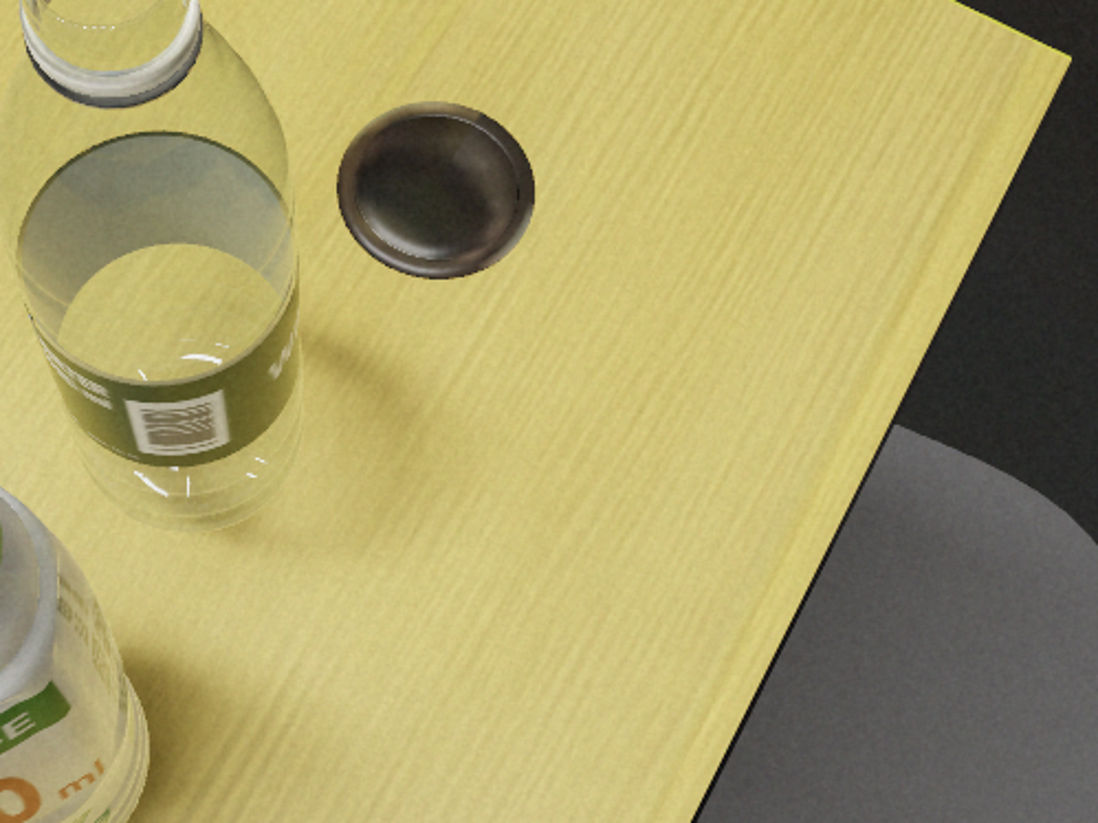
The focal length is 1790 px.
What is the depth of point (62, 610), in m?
0.352
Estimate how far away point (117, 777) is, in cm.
44.4
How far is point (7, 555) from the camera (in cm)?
32.5
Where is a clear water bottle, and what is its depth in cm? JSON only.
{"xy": [122, 137], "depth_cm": 32.2}
